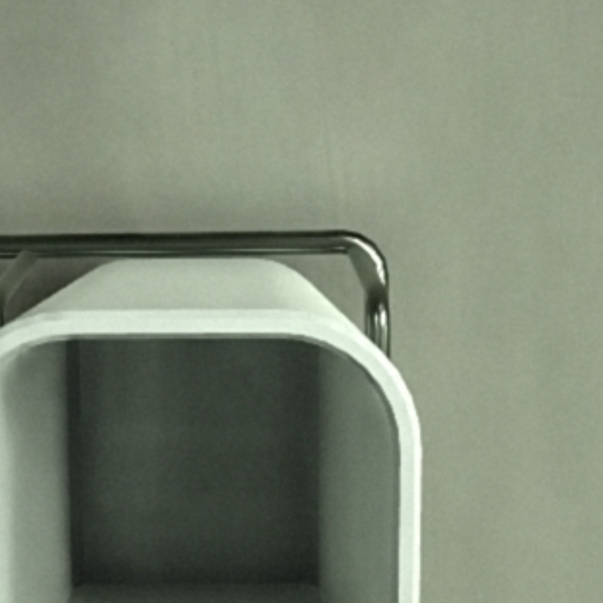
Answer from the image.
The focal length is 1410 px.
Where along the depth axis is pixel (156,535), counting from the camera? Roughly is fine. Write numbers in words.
twenty-one centimetres
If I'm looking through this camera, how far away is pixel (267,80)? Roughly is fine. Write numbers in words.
twenty-two centimetres
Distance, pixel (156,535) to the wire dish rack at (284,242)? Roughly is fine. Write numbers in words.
five centimetres
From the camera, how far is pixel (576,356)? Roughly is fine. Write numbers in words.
twenty-three centimetres
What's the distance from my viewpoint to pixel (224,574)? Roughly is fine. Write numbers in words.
twenty-one centimetres
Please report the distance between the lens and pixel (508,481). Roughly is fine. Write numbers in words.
twenty-three centimetres
